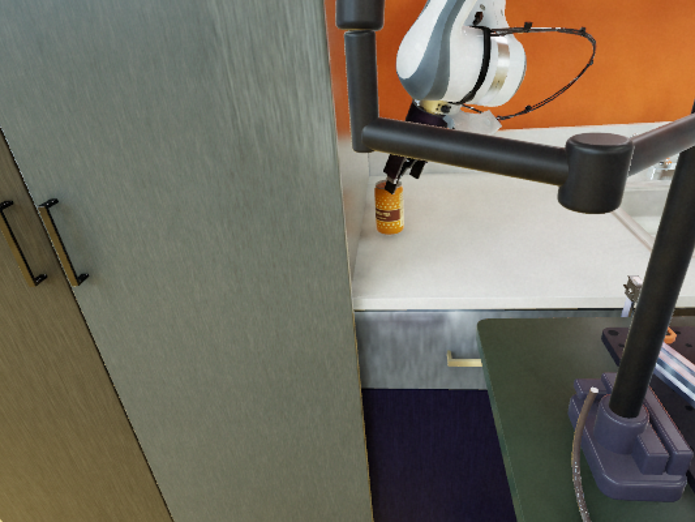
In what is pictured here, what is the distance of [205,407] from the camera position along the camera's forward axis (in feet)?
2.86

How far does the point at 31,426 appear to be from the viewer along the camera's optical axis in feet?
3.10

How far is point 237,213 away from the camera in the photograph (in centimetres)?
66.1

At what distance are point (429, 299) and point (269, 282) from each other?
256 mm

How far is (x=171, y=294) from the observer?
2.442 feet

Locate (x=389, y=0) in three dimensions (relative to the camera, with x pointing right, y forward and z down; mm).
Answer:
(98, 1070, -609)

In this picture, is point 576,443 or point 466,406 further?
point 466,406

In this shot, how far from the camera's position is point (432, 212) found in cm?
102.3

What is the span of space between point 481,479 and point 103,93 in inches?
37.65

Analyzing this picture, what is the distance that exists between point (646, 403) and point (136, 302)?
716mm

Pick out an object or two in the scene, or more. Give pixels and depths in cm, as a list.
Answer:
- drink can [386,208]: 90.1 cm

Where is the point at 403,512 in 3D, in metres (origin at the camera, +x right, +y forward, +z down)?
(0.125, 1.018, 0.560)

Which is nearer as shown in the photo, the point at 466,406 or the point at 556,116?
the point at 466,406

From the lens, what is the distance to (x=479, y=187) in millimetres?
1133

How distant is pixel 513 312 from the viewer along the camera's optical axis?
0.73 m

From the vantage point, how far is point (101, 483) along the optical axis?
1.02 meters

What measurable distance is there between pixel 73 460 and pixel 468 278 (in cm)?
91.8

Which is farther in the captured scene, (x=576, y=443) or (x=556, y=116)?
(x=556, y=116)
